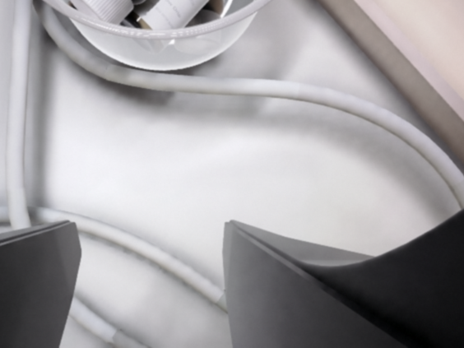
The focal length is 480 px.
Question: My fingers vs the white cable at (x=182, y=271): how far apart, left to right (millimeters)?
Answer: right by 7 mm

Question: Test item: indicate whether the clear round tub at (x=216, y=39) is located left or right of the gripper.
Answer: right

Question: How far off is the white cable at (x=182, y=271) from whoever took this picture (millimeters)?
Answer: 212 mm

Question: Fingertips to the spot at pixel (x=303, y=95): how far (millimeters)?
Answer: 111 mm

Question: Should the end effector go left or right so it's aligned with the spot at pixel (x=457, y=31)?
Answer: right

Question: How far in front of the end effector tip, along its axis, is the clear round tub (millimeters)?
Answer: 100 mm

